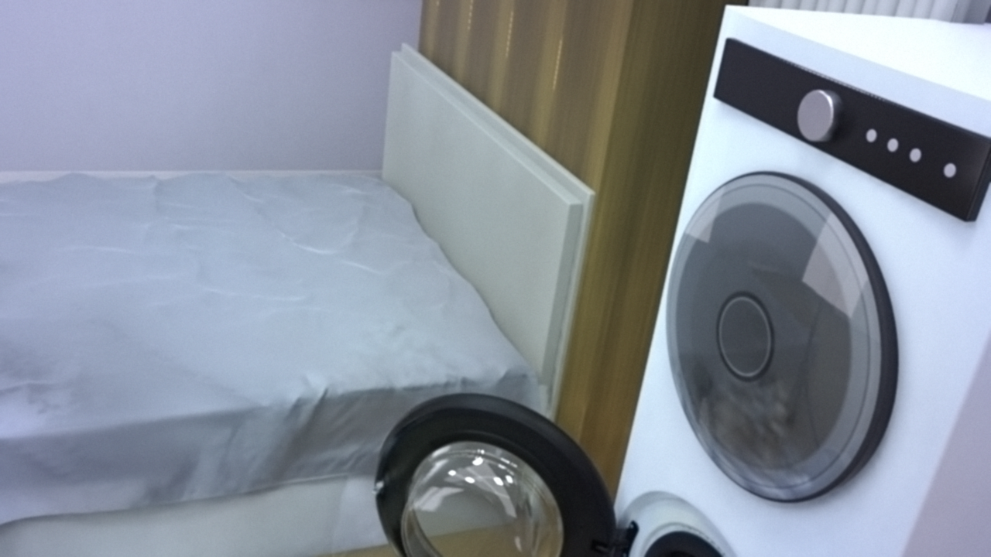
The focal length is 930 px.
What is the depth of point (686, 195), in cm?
149.7
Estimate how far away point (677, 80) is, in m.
2.04
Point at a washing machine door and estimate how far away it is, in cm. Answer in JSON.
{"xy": [782, 263], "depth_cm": 121.6}
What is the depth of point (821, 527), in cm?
123.0
